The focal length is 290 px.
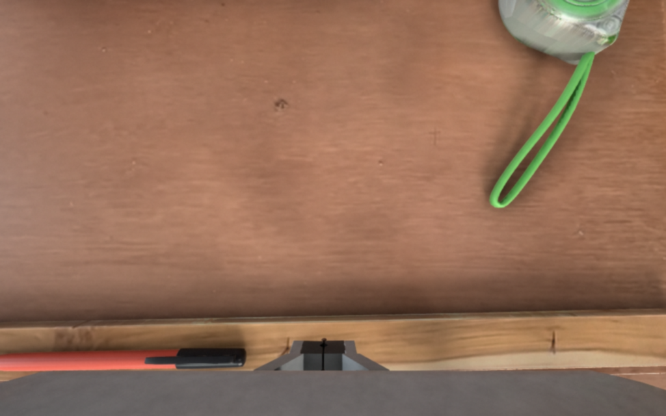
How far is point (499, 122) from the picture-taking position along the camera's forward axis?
18.6 centimetres

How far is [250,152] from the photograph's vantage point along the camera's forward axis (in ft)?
0.60

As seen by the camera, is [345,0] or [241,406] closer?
[241,406]

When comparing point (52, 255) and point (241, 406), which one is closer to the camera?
point (241, 406)

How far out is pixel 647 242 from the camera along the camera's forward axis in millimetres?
184

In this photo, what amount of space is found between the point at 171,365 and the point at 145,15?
20.9cm

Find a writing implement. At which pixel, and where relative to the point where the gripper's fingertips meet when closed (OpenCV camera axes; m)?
(203, 357), offset (-0.063, 0.005, 0.006)

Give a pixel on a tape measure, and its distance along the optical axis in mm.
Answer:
(564,39), 168 mm

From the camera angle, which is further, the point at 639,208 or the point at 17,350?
the point at 639,208

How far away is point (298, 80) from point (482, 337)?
0.618ft

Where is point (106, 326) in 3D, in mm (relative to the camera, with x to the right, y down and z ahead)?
(-127, 67, 165)

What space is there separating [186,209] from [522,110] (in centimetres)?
22.0

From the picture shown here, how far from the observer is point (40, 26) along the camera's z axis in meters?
0.18

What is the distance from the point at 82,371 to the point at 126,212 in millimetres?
108

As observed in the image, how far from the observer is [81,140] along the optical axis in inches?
7.15

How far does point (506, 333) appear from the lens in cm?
16.8

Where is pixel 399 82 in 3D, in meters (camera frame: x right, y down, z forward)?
(0.042, -0.080, 0.186)

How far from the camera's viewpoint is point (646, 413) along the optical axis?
0.07 meters

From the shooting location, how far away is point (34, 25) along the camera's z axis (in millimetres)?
184
